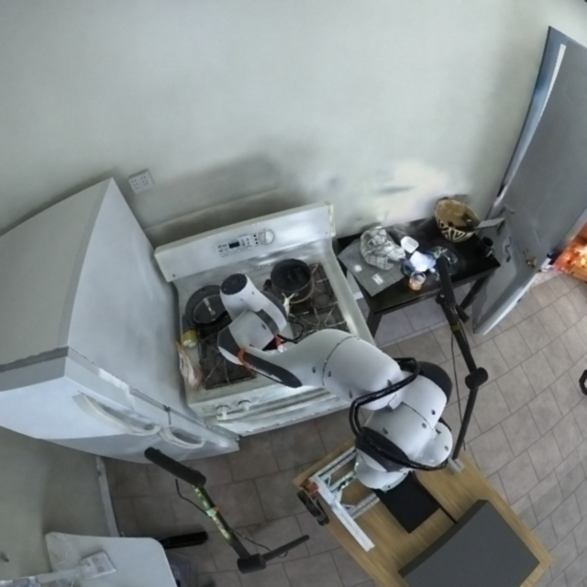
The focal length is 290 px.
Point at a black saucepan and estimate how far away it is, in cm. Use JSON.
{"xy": [291, 279], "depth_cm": 125.0}
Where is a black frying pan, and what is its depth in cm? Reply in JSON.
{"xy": [209, 292], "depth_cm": 124.3}
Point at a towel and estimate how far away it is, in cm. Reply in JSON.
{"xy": [381, 249], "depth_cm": 150.3}
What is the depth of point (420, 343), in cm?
202.2
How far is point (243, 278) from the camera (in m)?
0.68
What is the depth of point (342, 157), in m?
1.23
